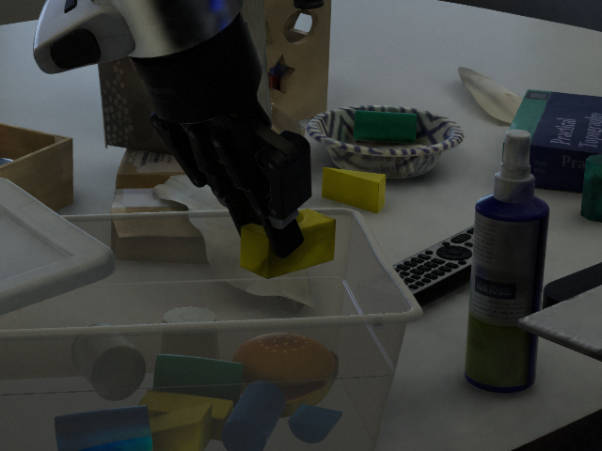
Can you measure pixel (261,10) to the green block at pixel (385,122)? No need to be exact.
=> Approx. 0.2 m
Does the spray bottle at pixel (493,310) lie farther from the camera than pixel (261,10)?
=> No
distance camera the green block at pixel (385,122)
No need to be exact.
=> Approx. 1.8 m
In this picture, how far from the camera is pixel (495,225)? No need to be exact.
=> Approx. 1.3 m
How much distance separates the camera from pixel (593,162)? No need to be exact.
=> Approx. 1.7 m
